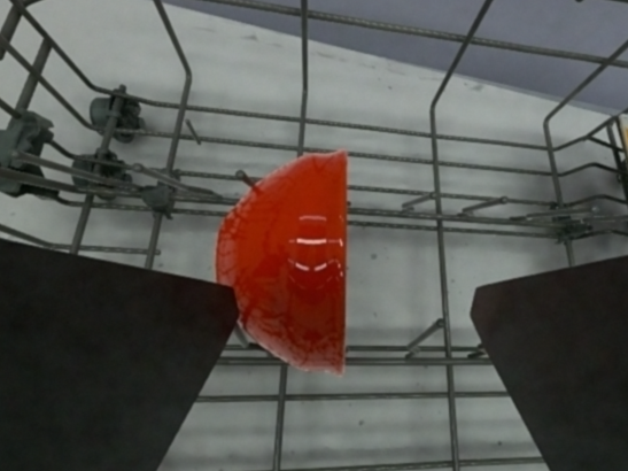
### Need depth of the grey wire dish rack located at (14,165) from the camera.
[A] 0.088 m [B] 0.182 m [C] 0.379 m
B

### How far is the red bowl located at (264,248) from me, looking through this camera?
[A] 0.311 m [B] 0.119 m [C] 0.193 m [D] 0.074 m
B

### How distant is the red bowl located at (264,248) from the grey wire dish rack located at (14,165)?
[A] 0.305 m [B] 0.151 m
B

